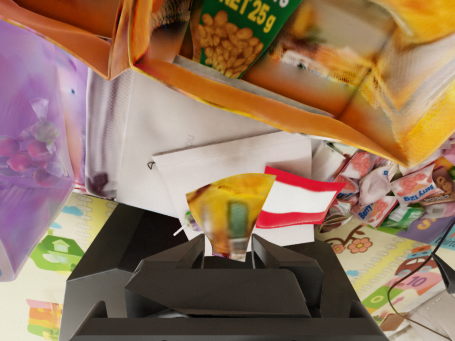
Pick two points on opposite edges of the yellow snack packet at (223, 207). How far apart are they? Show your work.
True size: about 5.4 cm
Endpoints: (185, 193), (256, 219)
Apparent size = sqrt((256 - 185)^2 + (219 - 193)^2) = 76 px
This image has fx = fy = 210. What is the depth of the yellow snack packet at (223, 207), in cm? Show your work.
Depth = focal length * true size / apparent size = 210 * 5.4 / 76 = 14.9 cm
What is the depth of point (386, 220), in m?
0.54
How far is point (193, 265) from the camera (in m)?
0.15
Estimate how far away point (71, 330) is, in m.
0.38
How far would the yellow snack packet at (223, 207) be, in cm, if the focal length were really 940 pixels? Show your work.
Depth = focal length * true size / apparent size = 940 * 5.4 / 76 = 66.8 cm
